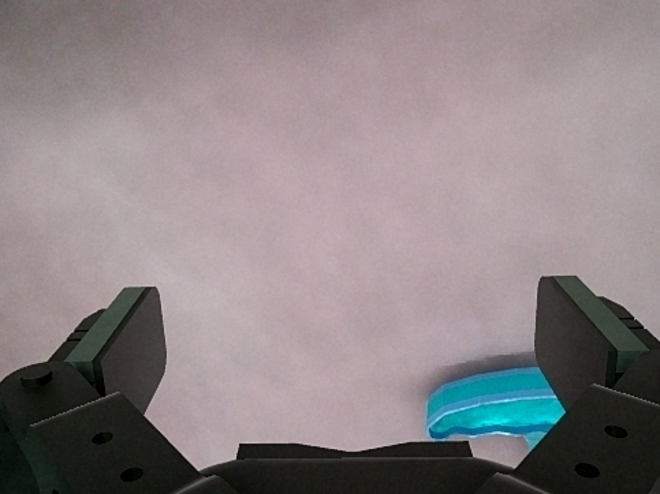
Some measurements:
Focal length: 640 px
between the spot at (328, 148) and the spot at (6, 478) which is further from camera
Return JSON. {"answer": "spot at (328, 148)"}
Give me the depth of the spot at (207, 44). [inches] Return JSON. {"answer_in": 9.5}
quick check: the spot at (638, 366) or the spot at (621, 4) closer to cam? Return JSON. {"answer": "spot at (638, 366)"}
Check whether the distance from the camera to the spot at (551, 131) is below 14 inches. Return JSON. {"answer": true}
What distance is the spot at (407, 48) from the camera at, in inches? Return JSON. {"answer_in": 9.1}
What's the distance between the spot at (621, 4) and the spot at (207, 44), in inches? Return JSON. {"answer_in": 5.8}
